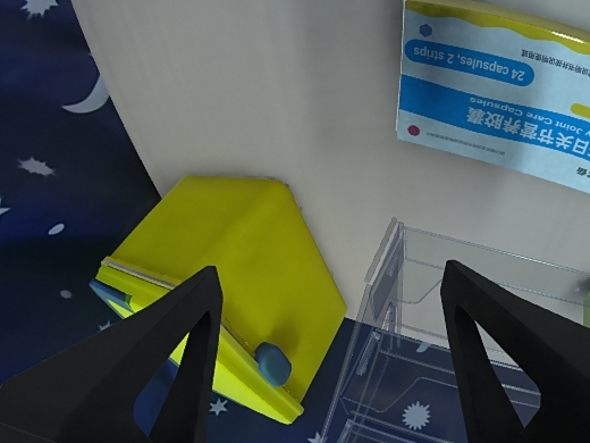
Measured from the camera, the surface at (160, 434) is 3.5 inches away.
The distance from the camera to the surface at (233, 23) is 8.8 inches.
In the comparison between the surface at (148, 292) and the surface at (428, 9), the closer to the camera is the surface at (428, 9).
Of the surface at (533, 331) and the surface at (177, 435), the camera is farther from the surface at (177, 435).
The actual distance between the surface at (148, 292) and the surface at (177, 435) is close to 7.6 inches.
